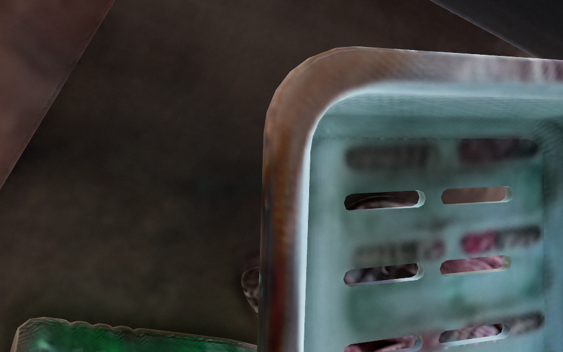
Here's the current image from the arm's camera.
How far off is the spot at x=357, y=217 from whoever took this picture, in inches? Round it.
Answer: approximately 5 inches
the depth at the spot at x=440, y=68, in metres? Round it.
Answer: approximately 0.10 metres
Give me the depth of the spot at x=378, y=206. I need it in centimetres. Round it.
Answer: approximately 35 centimetres
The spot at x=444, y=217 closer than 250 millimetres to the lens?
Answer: yes
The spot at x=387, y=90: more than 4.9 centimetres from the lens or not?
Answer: yes
